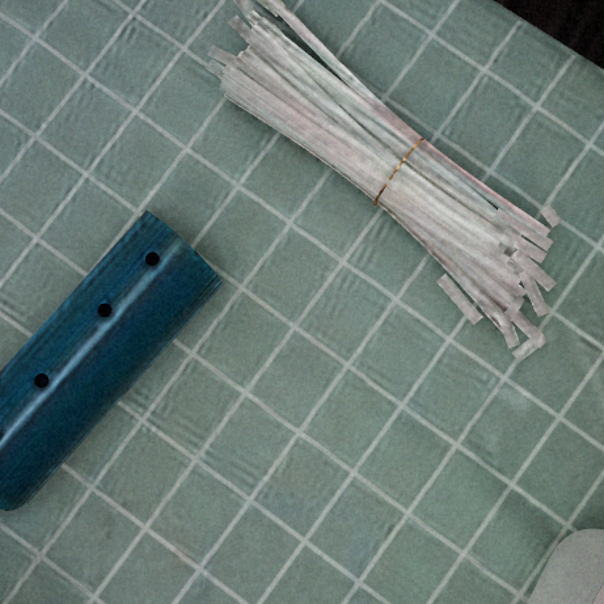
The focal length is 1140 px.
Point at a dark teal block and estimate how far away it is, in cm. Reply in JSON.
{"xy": [64, 377], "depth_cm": 63.4}
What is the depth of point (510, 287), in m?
0.653
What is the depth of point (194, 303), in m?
0.656
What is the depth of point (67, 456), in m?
0.657
